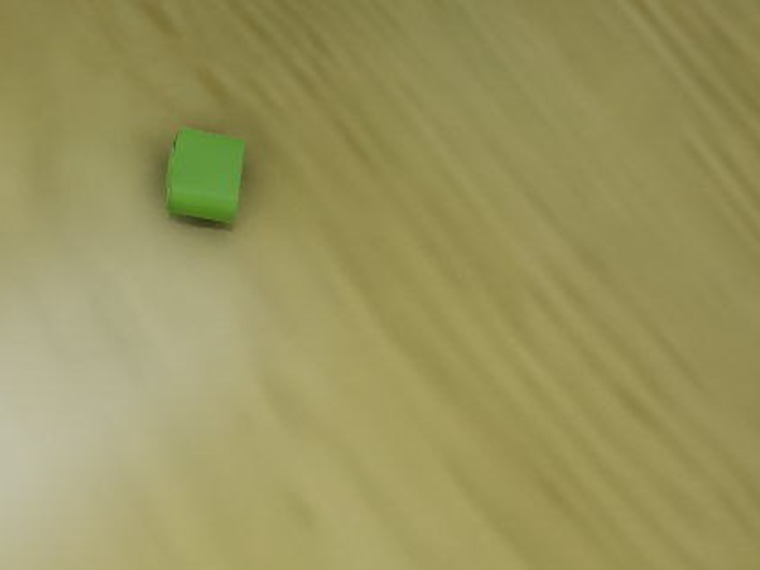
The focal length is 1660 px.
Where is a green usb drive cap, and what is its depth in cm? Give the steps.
Pixel: (199, 176)
Edges: (196, 216), (211, 132)
Span in pixels = √((211 − 196)² + (216 − 132)²) = 85 px
Physical span ≈ 1.8 cm
Distance = focal length × physical span / span in pixels = 1660 × 1.8 / 85 = 35.2 cm
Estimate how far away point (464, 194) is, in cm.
36.0
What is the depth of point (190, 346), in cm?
33.9
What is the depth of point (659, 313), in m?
0.36
